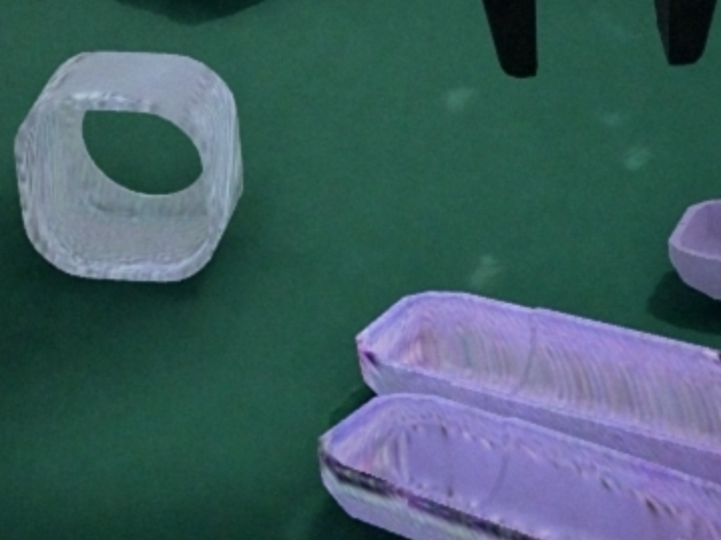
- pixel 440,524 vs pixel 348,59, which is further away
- pixel 348,59
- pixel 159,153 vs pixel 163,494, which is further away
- pixel 159,153
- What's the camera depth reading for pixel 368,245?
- 403 mm
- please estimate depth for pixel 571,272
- 394 mm
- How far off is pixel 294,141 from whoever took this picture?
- 429 mm
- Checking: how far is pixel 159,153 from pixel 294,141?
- 19 mm
